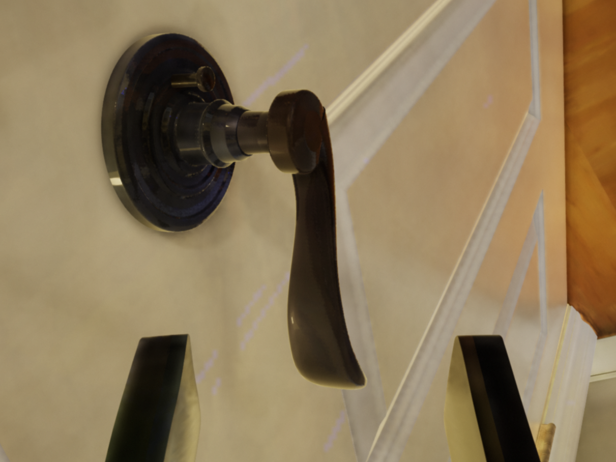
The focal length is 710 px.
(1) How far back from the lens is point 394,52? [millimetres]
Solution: approx. 445 millimetres
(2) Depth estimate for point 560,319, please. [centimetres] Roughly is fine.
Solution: approx. 120 centimetres
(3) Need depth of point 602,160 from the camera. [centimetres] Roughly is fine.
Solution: approx. 112 centimetres
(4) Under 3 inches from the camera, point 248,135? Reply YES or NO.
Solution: NO
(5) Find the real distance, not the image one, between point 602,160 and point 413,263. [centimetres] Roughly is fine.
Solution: approx. 77 centimetres
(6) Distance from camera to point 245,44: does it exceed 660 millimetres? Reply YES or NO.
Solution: NO
